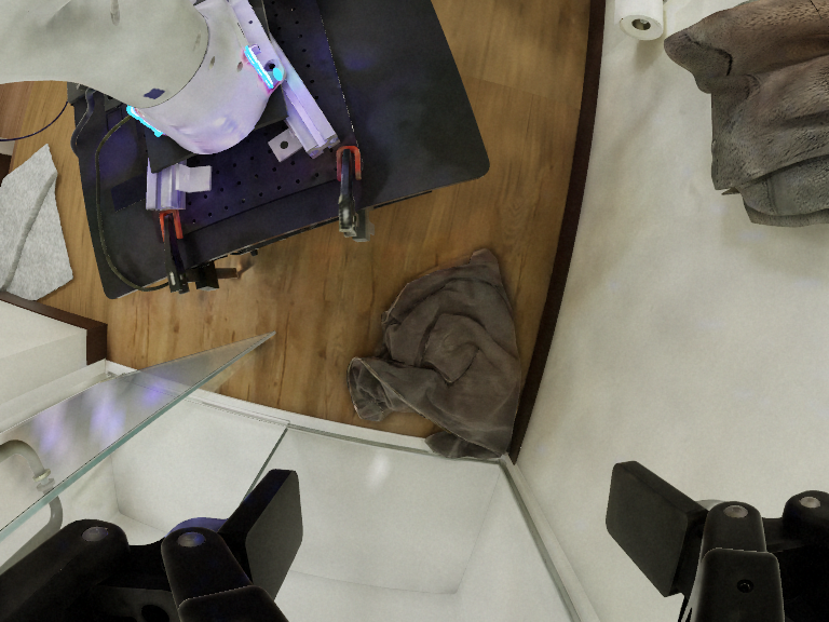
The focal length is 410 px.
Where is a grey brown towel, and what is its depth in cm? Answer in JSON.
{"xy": [426, 357], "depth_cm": 119.4}
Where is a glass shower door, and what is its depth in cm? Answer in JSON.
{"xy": [32, 460], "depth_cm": 33.4}
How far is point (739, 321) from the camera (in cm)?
46.9
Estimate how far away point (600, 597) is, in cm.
60.2
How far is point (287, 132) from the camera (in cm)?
46.6
